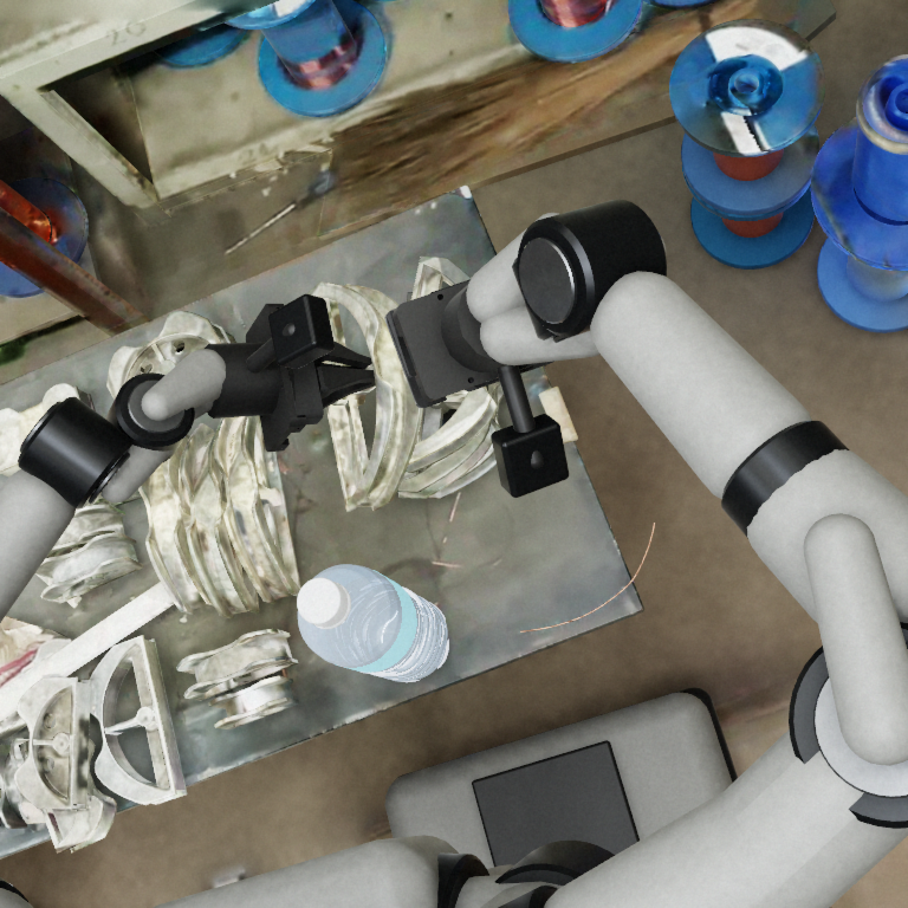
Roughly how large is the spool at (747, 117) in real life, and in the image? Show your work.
Actual span ~ 27.5 cm
Edge pixels: (747, 18), (747, 214)
Span in pixels = 214 - 18 = 196 px
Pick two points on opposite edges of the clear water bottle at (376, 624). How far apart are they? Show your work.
Actual span ~ 7.4 cm
Edge pixels: (355, 670), (397, 583)
Span in pixels = sqrt((397 - 355)**2 + (670 - 583)**2) = 97 px
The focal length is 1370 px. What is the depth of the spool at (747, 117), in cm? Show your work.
Depth = focal length * actual span / span in pixels = 1370 * 27.5 / 196 = 192.2 cm
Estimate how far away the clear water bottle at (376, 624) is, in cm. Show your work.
Depth = focal length * actual span / span in pixels = 1370 * 7.4 / 97 = 104.5 cm
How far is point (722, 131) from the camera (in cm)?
179.7
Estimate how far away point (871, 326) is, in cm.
209.5
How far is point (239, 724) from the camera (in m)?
1.238
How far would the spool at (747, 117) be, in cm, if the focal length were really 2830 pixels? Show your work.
Depth = focal length * actual span / span in pixels = 2830 * 27.5 / 196 = 397.1 cm
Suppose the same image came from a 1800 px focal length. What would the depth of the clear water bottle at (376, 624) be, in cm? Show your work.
Depth = focal length * actual span / span in pixels = 1800 * 7.4 / 97 = 137.3 cm
